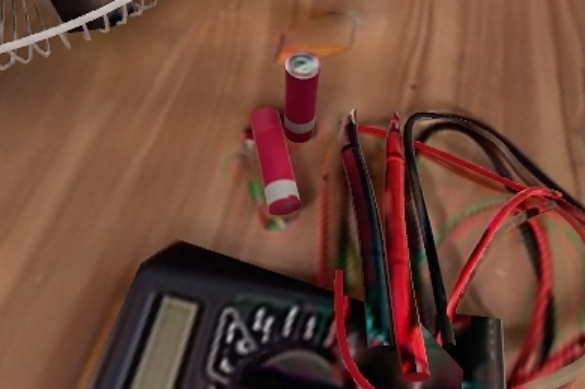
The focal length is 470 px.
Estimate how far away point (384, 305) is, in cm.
15.6
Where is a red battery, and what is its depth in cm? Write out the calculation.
Position in the image: (268, 144)
Edges: (264, 108), (286, 214)
Span in pixels = sqrt((286 - 264)^2 + (214 - 108)^2) = 108 px
Physical span ≈ 5.0 cm
Depth = focal length * physical span / span in pixels = 470 * 5.0 / 108 = 21.8 cm
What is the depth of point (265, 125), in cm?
21.5
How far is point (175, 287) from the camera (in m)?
0.17
